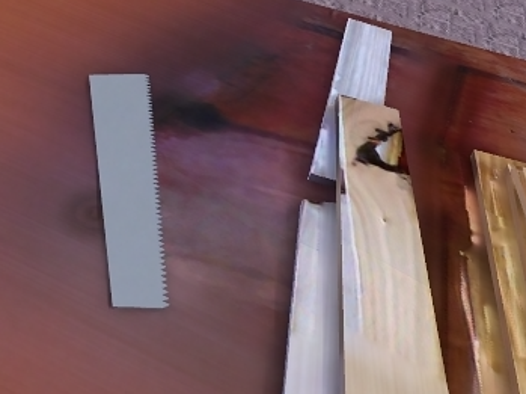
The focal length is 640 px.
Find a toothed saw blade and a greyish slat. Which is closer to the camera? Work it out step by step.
Toothed saw blade: at (131, 180), depth: about 40.9 cm
Greyish slat: at (312, 329), depth: about 34.9 cm
Compare the depths: 34.9 < 40.9
Closer: greyish slat
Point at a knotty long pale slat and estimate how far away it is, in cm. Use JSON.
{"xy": [380, 203], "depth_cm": 41.8}
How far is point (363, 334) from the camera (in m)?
0.345
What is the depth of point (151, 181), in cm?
41.1
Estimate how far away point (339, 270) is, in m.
0.375
